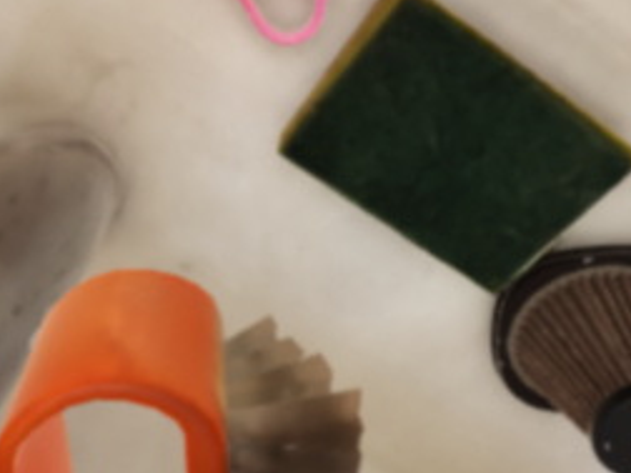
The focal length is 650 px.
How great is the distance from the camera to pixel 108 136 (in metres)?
0.286

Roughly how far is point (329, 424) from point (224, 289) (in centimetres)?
24.8

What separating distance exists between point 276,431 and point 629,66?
23.9cm

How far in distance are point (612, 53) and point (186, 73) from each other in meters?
0.167

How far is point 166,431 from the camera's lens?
318 millimetres

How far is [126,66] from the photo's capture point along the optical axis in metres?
0.272

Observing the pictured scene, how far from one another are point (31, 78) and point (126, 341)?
0.775 feet

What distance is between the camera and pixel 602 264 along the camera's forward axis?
29.9cm

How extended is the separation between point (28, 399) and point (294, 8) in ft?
0.728

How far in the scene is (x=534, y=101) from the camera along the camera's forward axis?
25.7cm

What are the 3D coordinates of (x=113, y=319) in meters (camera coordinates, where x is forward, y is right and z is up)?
(0.081, -0.026, -0.011)

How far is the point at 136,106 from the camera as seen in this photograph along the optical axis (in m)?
0.280

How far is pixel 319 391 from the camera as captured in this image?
0.086 metres

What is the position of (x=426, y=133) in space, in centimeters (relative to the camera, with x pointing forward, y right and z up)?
(26.2, 4.1, 4.0)

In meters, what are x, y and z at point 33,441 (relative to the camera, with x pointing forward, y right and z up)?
(0.085, -0.039, -0.028)

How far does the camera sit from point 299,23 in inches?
10.46

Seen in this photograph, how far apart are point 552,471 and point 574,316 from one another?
12.4cm

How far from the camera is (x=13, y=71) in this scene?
0.269 metres
